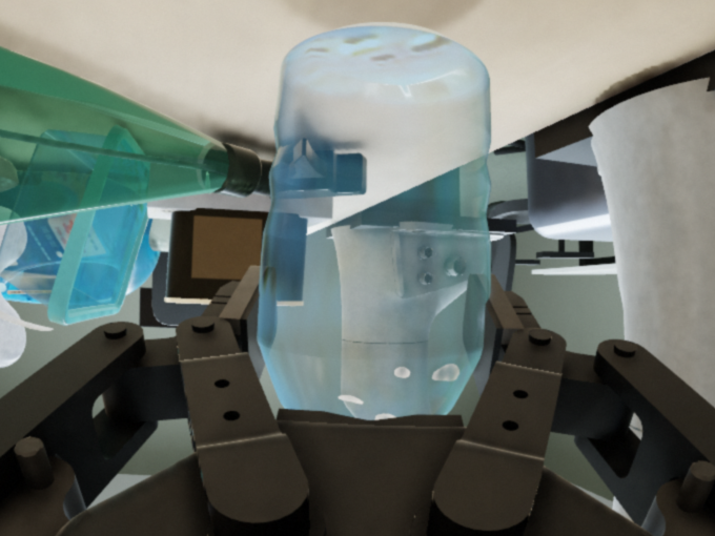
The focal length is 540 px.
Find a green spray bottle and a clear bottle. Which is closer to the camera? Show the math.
Green spray bottle: at (27, 148), depth ≈ 17.1 cm
Clear bottle: at (386, 94), depth ≈ 12.1 cm
Comparison: 12.1 < 17.1
Closer to the camera: clear bottle
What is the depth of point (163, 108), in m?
0.255
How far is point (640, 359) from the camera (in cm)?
9.8
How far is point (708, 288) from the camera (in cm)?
17.5
